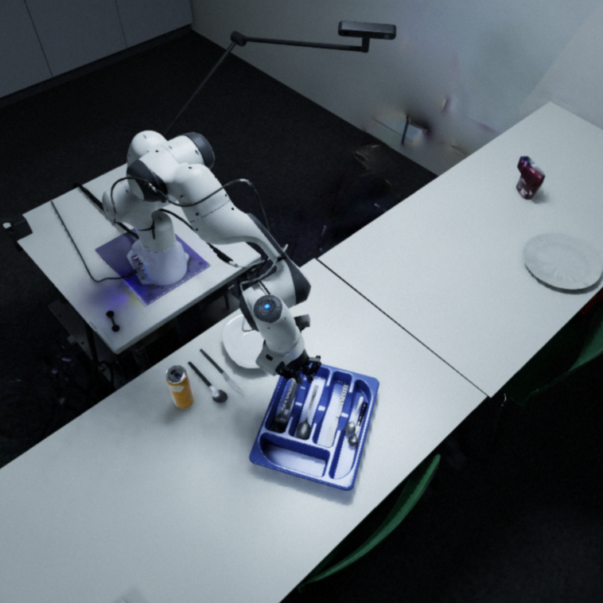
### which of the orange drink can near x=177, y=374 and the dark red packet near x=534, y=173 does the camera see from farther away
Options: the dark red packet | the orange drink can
the dark red packet

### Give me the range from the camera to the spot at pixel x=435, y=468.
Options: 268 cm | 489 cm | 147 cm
147 cm

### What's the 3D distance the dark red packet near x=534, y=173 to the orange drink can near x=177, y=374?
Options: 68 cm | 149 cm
149 cm

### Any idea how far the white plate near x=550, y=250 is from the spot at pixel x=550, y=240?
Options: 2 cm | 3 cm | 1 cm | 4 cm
4 cm

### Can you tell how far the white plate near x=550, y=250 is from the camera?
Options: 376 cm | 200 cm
200 cm

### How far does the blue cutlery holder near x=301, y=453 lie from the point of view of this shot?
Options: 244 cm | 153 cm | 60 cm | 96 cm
153 cm

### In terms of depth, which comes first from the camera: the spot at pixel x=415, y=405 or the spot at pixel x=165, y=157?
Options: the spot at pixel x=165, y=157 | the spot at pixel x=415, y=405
the spot at pixel x=165, y=157

